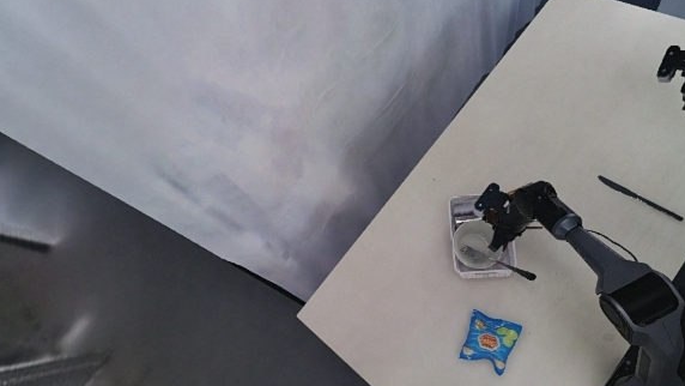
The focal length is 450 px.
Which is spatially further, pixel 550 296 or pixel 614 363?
pixel 550 296

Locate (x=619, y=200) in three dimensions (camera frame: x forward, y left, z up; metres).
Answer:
(1.197, -0.726, -0.020)

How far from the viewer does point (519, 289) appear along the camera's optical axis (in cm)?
117.4

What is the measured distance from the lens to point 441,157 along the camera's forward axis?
139.6 centimetres

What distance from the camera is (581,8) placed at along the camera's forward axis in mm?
1479

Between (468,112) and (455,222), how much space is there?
41.2 cm

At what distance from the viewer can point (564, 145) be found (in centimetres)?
130.2

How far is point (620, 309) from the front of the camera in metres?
0.700

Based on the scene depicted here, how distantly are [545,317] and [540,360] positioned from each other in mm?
104

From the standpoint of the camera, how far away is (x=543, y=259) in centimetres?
118.9

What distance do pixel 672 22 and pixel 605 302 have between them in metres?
1.100

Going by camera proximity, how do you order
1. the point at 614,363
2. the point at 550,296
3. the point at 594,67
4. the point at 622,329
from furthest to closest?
the point at 594,67 > the point at 550,296 > the point at 614,363 > the point at 622,329

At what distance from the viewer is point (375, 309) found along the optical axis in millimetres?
1256

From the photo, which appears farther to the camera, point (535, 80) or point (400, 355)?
point (535, 80)

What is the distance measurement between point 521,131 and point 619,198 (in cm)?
31.8

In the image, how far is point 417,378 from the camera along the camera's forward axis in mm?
1153

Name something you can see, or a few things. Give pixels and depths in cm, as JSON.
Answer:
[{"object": "metal table knife", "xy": [614, 185], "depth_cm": 121.4}, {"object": "metal fork", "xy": [529, 276], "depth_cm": 108.1}]

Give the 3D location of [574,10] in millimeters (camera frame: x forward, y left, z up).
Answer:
(1485, -757, 595)
